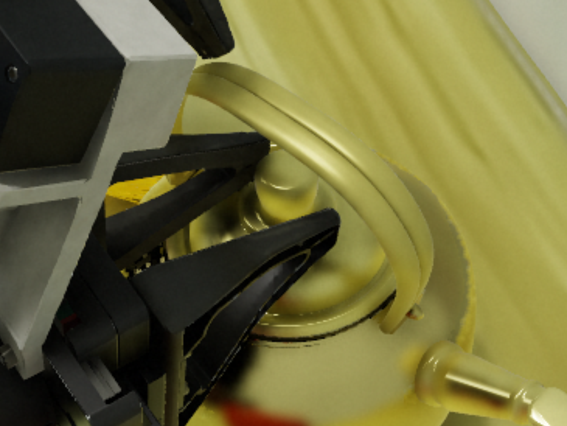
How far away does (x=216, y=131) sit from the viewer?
1.712 ft

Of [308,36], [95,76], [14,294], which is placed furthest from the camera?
[308,36]

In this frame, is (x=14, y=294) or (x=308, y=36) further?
(x=308, y=36)

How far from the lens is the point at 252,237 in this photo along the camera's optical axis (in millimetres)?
313

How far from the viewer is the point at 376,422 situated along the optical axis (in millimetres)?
363

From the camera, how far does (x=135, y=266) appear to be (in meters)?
0.380

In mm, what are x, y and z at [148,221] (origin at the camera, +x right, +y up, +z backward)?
(-42, -3, -352)

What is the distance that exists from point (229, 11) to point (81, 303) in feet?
1.018

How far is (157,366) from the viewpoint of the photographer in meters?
0.295

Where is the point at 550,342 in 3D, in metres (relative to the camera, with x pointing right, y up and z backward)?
(0.109, -0.053, -0.460)

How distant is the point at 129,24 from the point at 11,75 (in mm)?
33

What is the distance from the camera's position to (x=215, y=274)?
0.296m

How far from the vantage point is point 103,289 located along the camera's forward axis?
28.1cm

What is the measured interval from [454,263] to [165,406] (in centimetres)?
11.7

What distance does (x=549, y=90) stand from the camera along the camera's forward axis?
20.90 inches

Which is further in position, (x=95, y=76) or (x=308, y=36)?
(x=308, y=36)

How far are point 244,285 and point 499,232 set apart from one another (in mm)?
210
